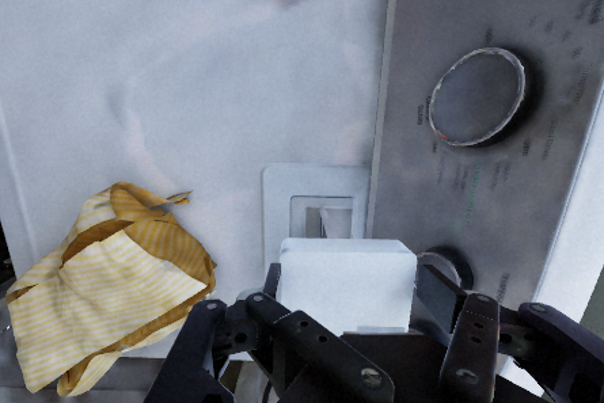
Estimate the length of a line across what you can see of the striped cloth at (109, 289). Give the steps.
True span: about 17.1 cm
Opposite edges: (69, 231), (148, 344)
Span in the image = sqrt((148 - 69)^2 + (344 - 231)^2) = 138 px
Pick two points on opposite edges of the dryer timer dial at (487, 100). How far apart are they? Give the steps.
True span: about 7.0 cm
Opposite edges: (452, 65), (516, 130)
Span in the image = sqrt((516 - 452)^2 + (130 - 65)^2) = 91 px
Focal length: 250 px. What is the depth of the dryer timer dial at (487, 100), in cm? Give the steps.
Distance = focal length * true span / span in the image = 250 * 7.0 / 91 = 19.2 cm
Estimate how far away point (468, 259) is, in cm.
22.7
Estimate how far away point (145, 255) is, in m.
0.28
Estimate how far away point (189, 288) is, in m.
0.31
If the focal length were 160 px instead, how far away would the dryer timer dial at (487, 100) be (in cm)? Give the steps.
Distance = focal length * true span / span in the image = 160 * 7.0 / 91 = 12.3 cm
